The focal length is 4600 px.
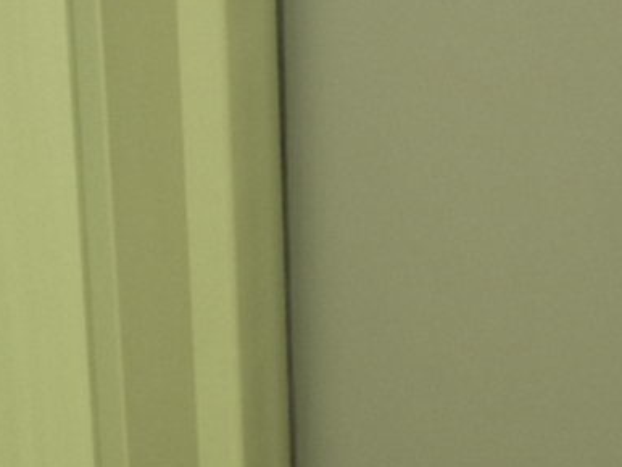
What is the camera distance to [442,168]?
3.783 feet

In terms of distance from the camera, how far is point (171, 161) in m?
1.12

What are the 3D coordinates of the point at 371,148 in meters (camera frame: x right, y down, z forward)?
(0.015, -0.021, 1.158)

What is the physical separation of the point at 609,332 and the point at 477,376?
4.4 cm

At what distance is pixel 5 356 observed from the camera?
3.694 feet

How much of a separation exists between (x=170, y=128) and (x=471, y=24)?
78 mm

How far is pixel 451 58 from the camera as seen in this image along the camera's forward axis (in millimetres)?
1130

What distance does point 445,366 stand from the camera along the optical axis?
1.20 metres

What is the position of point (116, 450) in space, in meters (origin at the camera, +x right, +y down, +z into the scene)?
(-0.048, 0.054, 1.144)

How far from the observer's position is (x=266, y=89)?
1140 millimetres

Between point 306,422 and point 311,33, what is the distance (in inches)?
5.17

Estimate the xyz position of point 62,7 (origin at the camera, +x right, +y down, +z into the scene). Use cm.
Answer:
(-5.7, -5.2, 105.4)

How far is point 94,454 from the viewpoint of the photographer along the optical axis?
1144mm

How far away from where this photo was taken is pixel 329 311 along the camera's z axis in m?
1.20

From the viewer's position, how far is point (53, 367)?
1125 millimetres

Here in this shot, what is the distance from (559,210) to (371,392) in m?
0.09

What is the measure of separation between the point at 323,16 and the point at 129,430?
11.3 centimetres
